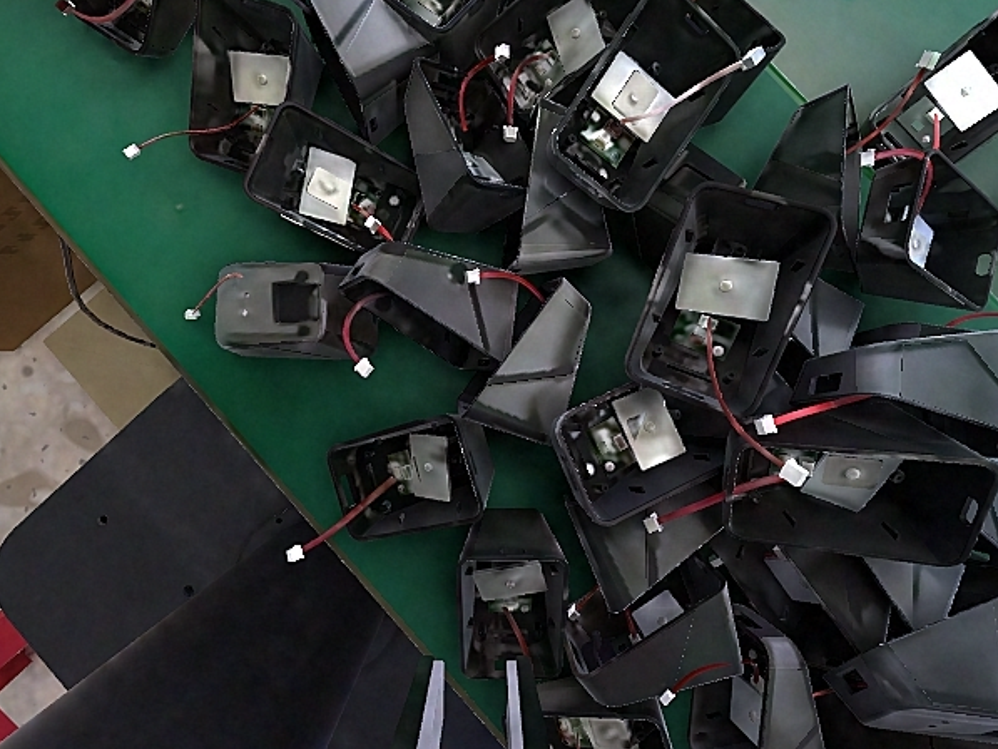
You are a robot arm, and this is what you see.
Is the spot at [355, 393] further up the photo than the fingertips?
Yes
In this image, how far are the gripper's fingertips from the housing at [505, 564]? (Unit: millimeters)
48 millimeters
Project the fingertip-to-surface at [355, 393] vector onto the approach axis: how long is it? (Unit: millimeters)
61 millimeters
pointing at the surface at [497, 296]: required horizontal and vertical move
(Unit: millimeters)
7 millimeters to the right / 128 millimeters up
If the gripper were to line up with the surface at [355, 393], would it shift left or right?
Left
